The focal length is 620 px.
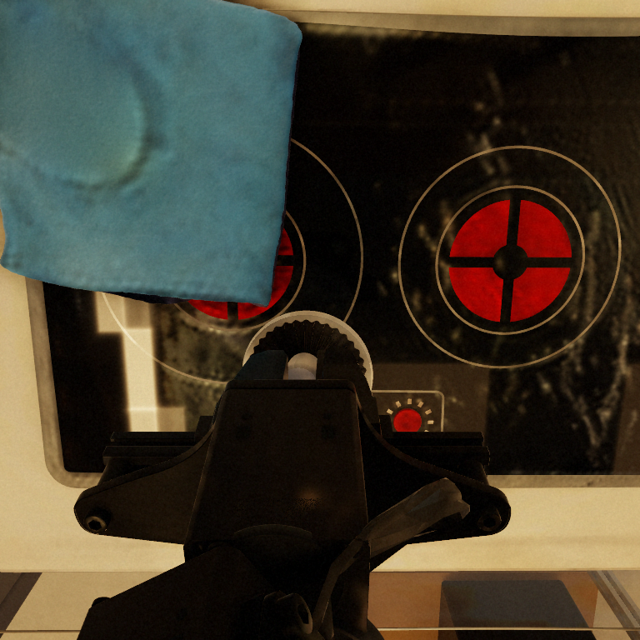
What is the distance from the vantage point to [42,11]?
221 millimetres

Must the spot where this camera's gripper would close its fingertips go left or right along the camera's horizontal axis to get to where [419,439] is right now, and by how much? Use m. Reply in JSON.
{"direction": "right", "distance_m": 0.033}

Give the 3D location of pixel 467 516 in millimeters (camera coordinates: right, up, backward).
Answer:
(34, -46, -145)

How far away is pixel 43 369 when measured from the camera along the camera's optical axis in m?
0.264

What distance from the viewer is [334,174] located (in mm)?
245

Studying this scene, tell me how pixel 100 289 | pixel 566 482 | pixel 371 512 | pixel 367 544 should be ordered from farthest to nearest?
pixel 566 482, pixel 100 289, pixel 371 512, pixel 367 544

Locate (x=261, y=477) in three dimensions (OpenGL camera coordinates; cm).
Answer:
(-1.0, -2.7, -10.5)

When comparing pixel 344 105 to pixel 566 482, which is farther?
pixel 566 482

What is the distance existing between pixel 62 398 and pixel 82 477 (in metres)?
0.038

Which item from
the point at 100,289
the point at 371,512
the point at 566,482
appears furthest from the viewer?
the point at 566,482

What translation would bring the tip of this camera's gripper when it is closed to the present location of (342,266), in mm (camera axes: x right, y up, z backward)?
(16, 40, -50)

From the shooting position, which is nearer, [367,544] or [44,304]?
[367,544]

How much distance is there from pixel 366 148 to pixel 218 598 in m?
0.193

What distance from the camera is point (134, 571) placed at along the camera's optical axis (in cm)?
29.6

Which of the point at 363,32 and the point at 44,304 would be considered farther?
the point at 44,304

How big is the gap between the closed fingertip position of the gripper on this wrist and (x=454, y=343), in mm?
87

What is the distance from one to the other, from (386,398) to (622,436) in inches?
4.20

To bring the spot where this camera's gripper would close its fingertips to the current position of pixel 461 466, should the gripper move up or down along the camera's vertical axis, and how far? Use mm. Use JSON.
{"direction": "down", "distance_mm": 19}

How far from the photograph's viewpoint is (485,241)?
25.2cm

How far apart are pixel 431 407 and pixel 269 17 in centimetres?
16.8

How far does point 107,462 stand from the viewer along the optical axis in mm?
160

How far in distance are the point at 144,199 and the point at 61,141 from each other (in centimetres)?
3.6

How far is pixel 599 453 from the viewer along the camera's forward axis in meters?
0.278

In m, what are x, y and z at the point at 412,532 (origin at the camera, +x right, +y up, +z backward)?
(0.014, -0.033, -0.097)

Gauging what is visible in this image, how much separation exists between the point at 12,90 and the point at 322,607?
0.718ft

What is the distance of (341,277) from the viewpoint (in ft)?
0.838

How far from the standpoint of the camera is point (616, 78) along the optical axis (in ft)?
0.777
